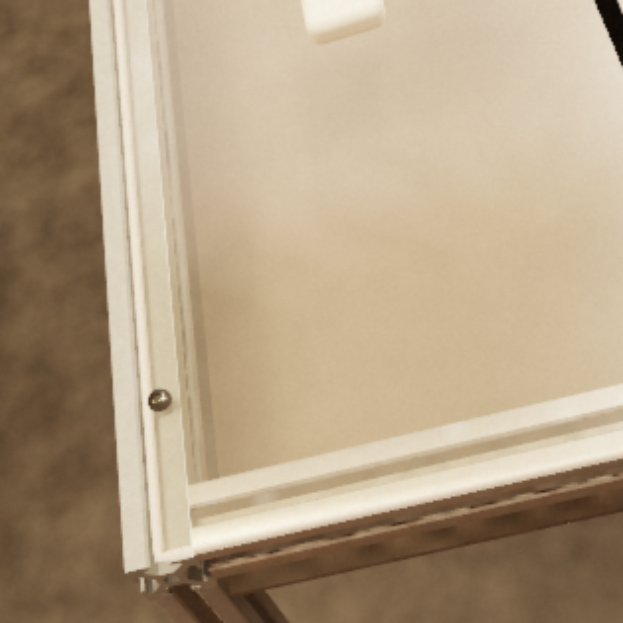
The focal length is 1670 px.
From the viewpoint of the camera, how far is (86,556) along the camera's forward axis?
154.9cm

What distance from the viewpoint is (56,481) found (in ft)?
5.252

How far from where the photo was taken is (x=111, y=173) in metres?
0.765

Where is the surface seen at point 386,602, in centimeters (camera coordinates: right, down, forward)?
(6.6, 25.3, 144.4)

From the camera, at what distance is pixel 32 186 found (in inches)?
71.08

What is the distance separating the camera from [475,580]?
1433 millimetres

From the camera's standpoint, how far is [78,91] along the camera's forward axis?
1.859 meters

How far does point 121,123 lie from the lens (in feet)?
2.590

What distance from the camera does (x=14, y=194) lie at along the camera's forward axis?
71.12 inches

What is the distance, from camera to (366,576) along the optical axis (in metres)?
1.462
